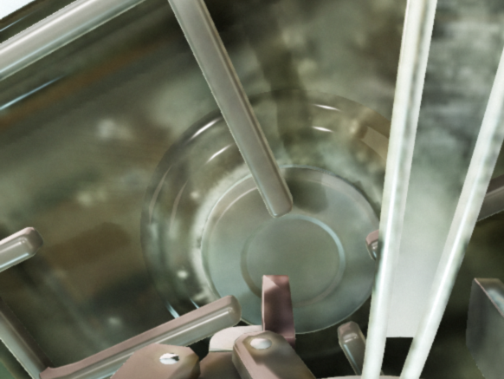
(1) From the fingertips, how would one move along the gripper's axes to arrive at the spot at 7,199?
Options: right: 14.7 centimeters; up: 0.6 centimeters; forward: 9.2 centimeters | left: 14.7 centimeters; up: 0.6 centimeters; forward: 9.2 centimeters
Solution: left: 14.7 centimeters; up: 0.6 centimeters; forward: 9.2 centimeters
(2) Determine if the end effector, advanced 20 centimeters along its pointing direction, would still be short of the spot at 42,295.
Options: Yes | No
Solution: No
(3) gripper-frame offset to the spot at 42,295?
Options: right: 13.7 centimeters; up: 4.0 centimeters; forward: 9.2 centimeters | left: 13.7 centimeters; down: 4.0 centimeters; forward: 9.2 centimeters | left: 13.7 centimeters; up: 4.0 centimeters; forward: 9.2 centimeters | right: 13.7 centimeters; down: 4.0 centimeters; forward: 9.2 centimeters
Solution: left: 13.7 centimeters; down: 4.0 centimeters; forward: 9.2 centimeters
